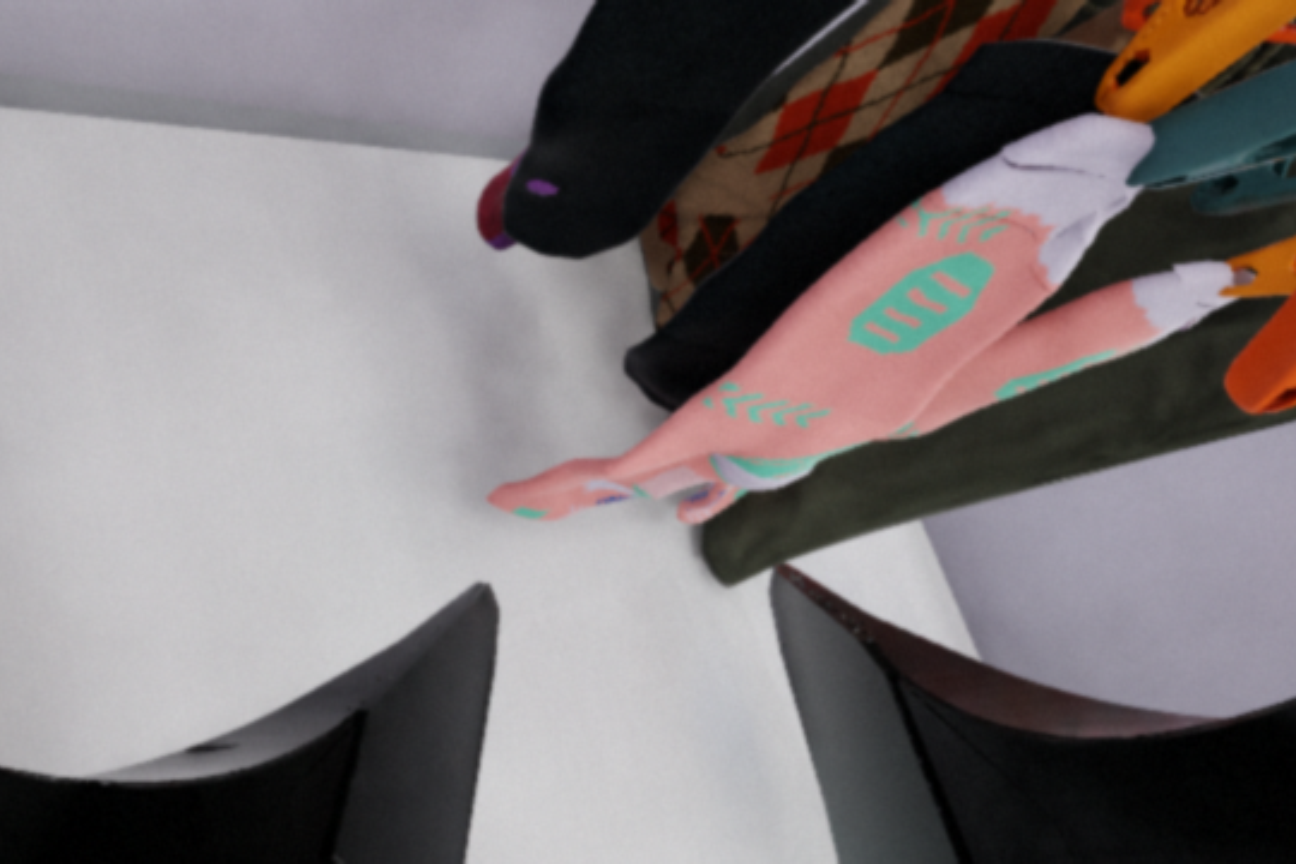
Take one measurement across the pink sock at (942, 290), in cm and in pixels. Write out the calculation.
Real size ~ 28.3 cm
Opposite edges: (642, 496), (1151, 148)
Size in the image = sqrt((1151 - 642)**2 + (496 - 148)**2) = 617 px
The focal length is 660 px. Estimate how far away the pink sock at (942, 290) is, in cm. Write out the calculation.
Depth = focal length * real size / size in the image = 660 * 28.3 / 617 = 30.3 cm
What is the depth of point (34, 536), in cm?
34.2
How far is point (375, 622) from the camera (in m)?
0.422
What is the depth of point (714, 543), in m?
0.575
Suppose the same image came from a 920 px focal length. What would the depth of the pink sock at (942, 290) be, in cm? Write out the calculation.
Depth = focal length * real size / size in the image = 920 * 28.3 / 617 = 42.2 cm
